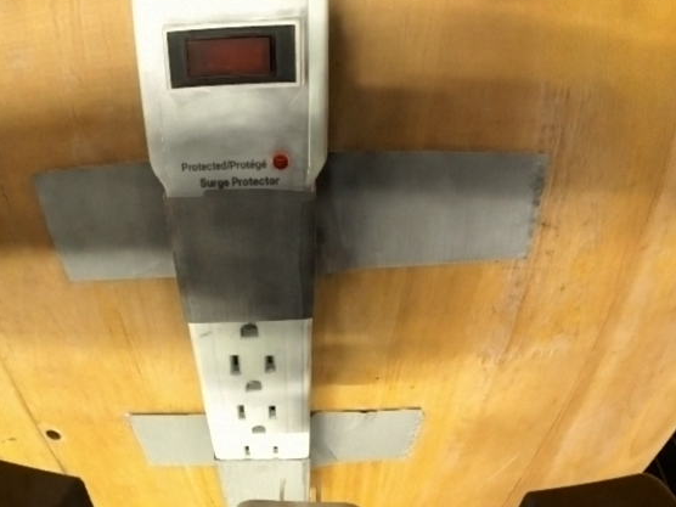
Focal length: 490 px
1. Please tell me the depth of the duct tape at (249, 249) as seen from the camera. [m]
0.144 metres.
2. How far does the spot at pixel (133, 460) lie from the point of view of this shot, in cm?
24.5 centimetres.
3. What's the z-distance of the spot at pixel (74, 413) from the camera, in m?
0.219 metres.
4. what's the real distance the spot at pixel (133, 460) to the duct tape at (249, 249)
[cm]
18.0 centimetres.
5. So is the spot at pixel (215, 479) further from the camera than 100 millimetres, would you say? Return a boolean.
True
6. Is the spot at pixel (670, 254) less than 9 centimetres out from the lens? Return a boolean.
False
